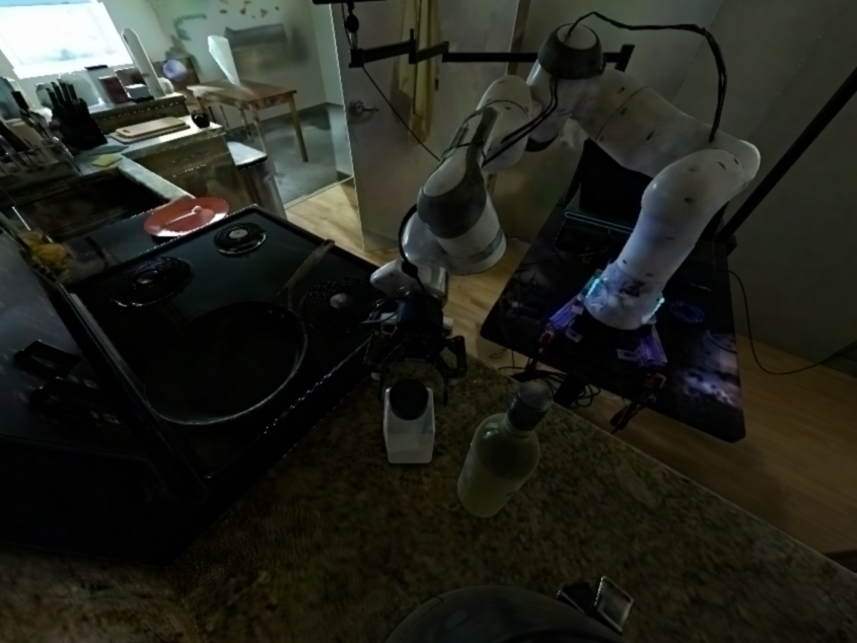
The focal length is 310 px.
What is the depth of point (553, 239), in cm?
116.9
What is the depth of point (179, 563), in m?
0.444
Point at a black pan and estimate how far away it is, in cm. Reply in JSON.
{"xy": [262, 355], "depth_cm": 60.4}
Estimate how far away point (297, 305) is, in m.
0.727
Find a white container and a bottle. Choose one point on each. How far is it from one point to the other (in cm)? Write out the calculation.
White container: pixel (403, 439), depth ≈ 45.2 cm
Bottle: pixel (491, 456), depth ≈ 32.8 cm
Offset in the image plane ≈ 9.8 cm
Depth offset = 45.2 - 32.8 = 12.4 cm
Straight-line distance = √(offset in the image plane² + depth offset²) = √(9.8² + 12.4²) = 15.8 cm
